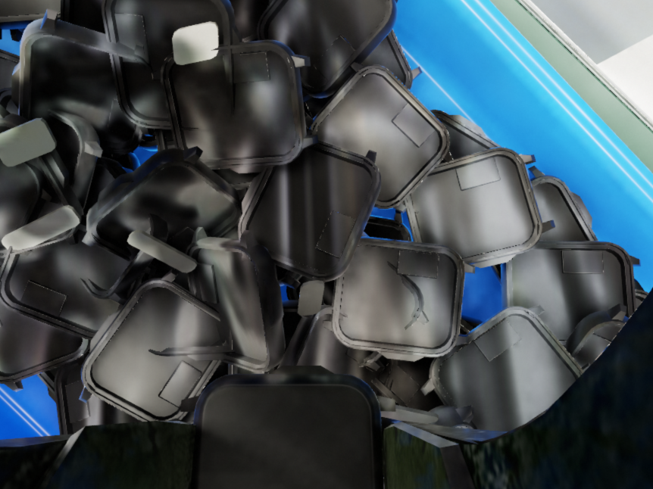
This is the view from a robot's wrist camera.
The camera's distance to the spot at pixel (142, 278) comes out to 168 millimetres.
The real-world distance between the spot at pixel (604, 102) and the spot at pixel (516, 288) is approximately 82 millimetres.
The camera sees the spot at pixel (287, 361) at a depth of 150 millimetres.
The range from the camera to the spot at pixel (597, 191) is 169 millimetres.
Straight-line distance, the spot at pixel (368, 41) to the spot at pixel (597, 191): 94 millimetres.
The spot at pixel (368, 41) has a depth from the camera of 156 millimetres.
